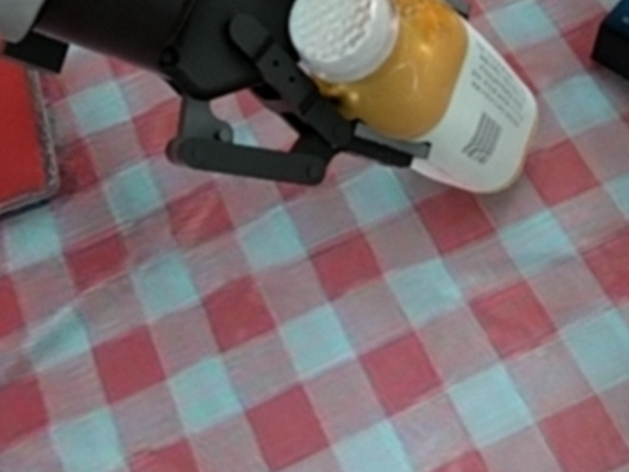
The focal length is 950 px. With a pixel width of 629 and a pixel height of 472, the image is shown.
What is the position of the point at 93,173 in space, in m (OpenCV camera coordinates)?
(-0.126, -0.035, 0.529)

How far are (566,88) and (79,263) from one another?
11.11 inches

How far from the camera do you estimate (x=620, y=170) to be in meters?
0.509

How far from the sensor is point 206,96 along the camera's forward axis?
351 mm

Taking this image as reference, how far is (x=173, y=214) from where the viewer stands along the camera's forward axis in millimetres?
514

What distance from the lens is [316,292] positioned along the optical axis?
49.2 cm

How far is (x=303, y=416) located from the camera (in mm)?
470

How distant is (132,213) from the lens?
51.6cm

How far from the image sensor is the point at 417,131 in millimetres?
379

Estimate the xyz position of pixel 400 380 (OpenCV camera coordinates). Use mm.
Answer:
(40, 67, 474)

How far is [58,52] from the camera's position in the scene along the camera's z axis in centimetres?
38.4

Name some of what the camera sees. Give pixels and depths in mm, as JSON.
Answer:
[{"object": "orange juice drink bottle", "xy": [432, 73], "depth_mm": 366}]
